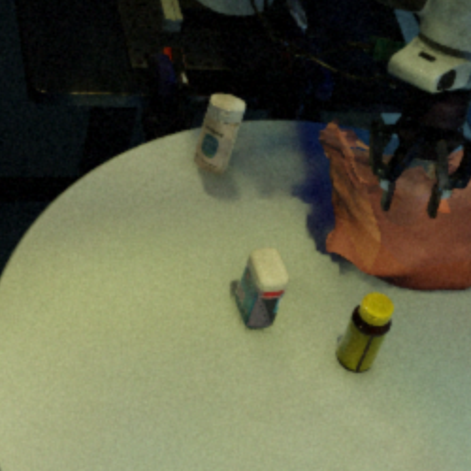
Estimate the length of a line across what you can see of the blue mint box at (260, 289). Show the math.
Real span ≈ 10.6 cm
Edges: (247, 327), (276, 249)
Span in the image = √((276 - 247)² + (327 - 249)²) = 83 px
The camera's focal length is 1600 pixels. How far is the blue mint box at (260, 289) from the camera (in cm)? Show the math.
Depth = focal length × real span / span in the image = 1600 × 10.6 / 83 = 204.3 cm
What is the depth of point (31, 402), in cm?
179.7
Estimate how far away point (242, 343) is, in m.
1.95
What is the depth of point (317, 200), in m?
2.15
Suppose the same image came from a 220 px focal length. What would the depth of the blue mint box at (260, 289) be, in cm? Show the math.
Depth = focal length × real span / span in the image = 220 × 10.6 / 83 = 28.1 cm
